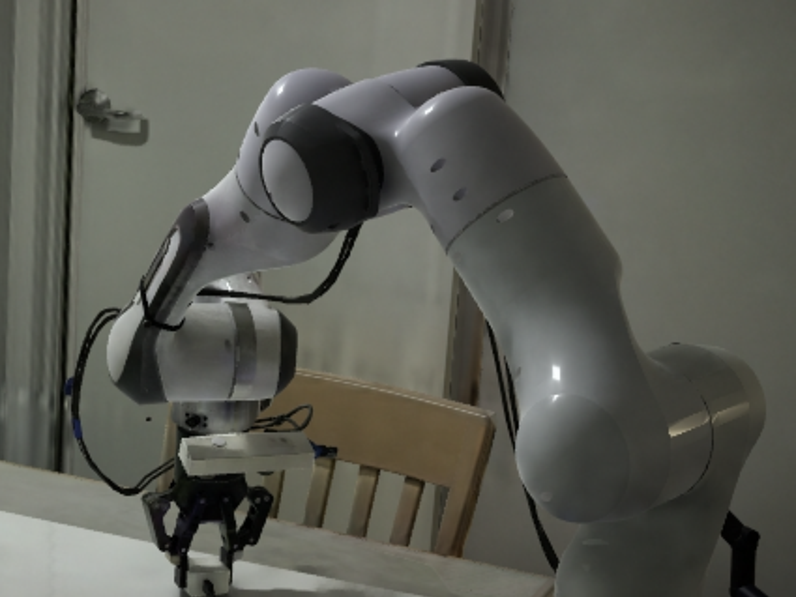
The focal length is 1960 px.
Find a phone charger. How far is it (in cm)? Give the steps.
Position in the image: (203, 566)
Edge pixels: (187, 576), (229, 576)
Span in the image = 229 − 187 = 42 px
Physical span ≈ 4.5 cm
Depth = focal length × physical span ÷ span in the image = 1960 × 4.5 ÷ 42 = 210.0 cm
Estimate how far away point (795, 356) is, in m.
3.53
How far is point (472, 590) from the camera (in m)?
2.15
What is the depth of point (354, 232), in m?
1.76
